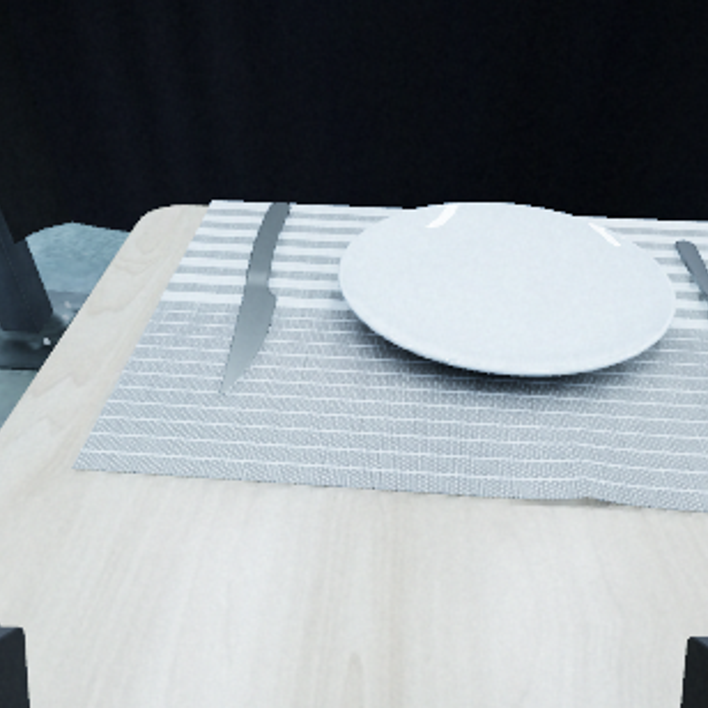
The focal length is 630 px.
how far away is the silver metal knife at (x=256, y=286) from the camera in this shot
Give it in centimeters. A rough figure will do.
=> 43 centimeters.
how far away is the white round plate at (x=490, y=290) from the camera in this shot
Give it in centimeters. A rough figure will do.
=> 42 centimeters.
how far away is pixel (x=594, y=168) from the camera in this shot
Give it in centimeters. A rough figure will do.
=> 132 centimeters.
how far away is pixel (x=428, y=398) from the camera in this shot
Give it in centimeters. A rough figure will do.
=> 35 centimeters.
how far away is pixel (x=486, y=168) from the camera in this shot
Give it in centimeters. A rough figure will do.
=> 134 centimeters.
